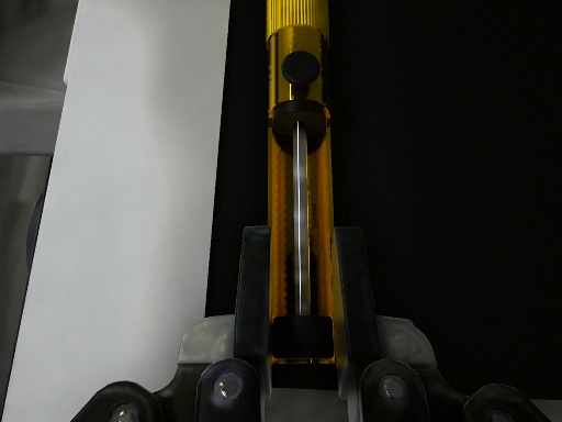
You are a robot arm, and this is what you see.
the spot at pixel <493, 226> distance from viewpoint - 5 inches
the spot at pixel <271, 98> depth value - 5 inches
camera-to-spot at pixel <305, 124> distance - 5 inches
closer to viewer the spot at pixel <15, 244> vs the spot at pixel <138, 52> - the spot at pixel <138, 52>
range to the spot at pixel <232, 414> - 3 inches
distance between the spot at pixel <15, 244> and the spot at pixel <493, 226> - 51 inches
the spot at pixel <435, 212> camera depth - 5 inches
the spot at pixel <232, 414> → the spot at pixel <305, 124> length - 3 inches
